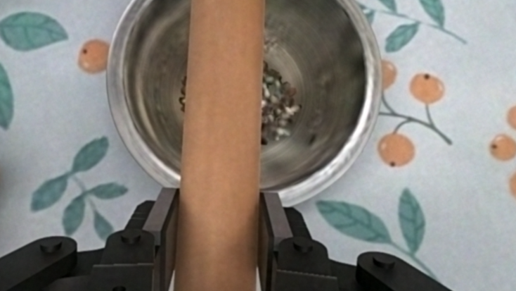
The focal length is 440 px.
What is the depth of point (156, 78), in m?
0.251
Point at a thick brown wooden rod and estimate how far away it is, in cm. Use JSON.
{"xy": [226, 88], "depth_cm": 14.3}
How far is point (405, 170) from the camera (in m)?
0.261
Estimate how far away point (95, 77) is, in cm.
27.4
